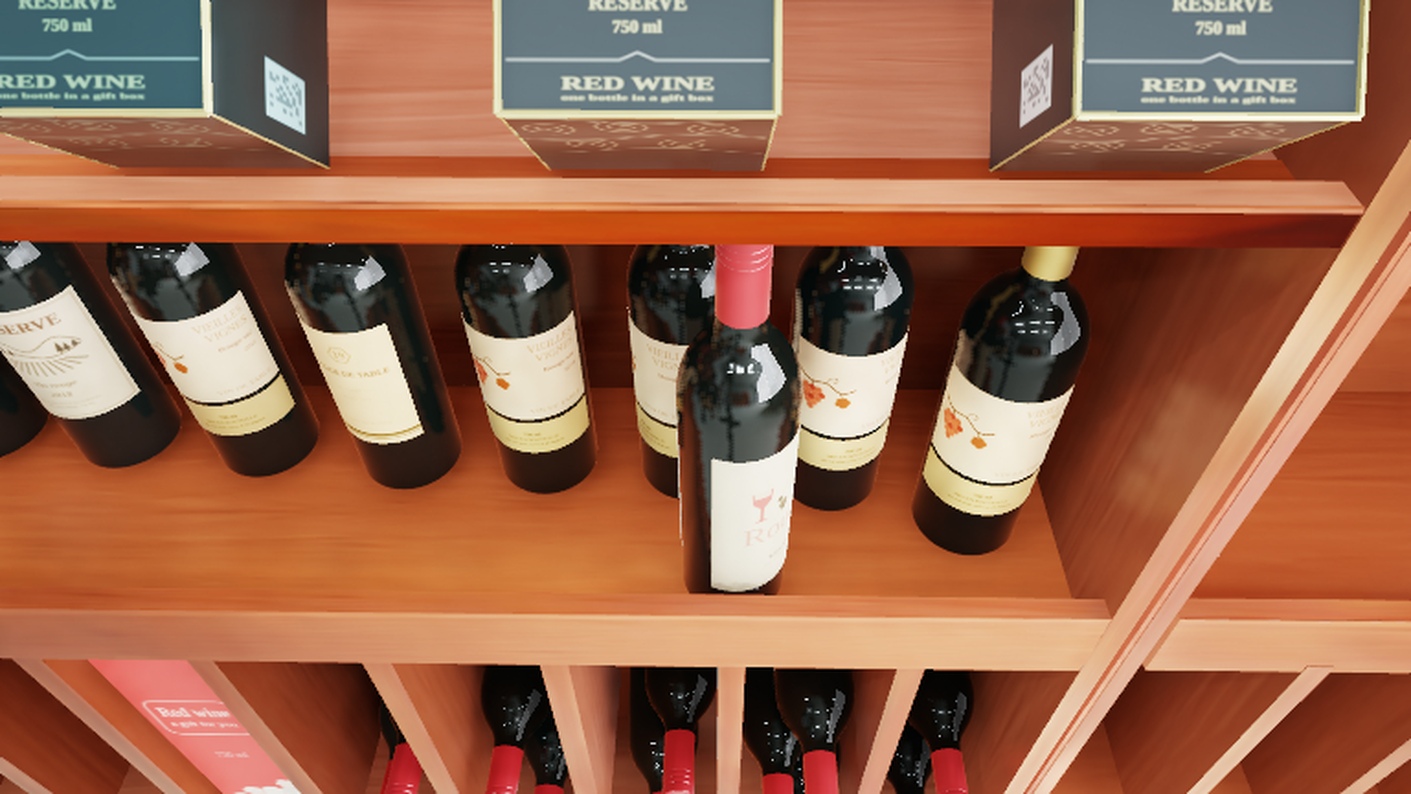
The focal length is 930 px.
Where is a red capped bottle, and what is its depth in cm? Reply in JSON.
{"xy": [752, 462], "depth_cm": 50.0}
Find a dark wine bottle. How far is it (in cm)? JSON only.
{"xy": [507, 300], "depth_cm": 55.2}
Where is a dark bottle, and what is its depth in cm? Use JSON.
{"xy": [994, 388], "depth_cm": 53.5}
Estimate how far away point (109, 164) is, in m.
0.40
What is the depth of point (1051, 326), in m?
0.51
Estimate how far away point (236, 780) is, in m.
0.83
